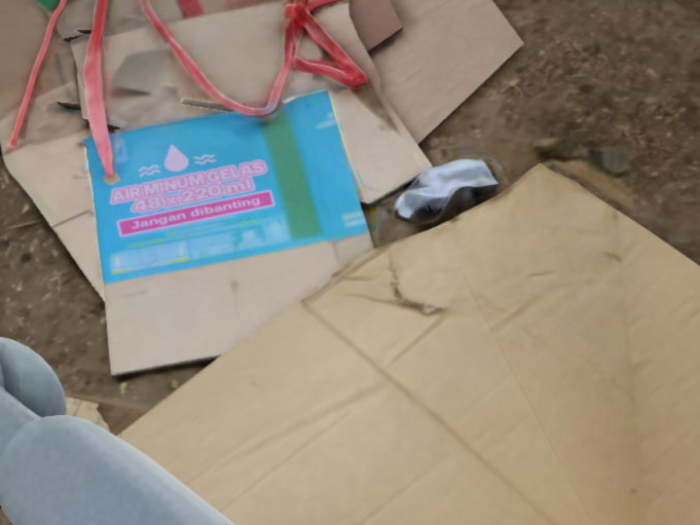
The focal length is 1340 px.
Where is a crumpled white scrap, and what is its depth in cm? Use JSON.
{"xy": [459, 182], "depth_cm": 155.3}
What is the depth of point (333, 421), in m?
1.380
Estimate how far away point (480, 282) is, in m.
1.463
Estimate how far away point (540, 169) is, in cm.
155.4
